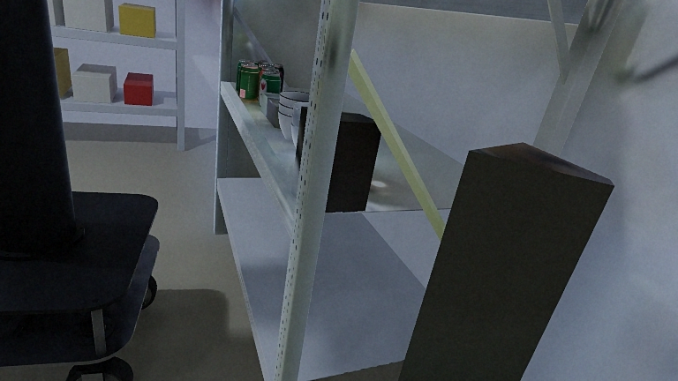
Operator: How much distance separates the camera from pixel (84,92) (cm)? Leave out the unit.
Robot: 240.4
Operator: How much distance separates the camera from the can at (244,76) (cm)? Leave out the unit.
Robot: 131.3
Operator: How much distance separates the camera from pixel (296,178) (cm)? Leave out the unit.
Robot: 71.9
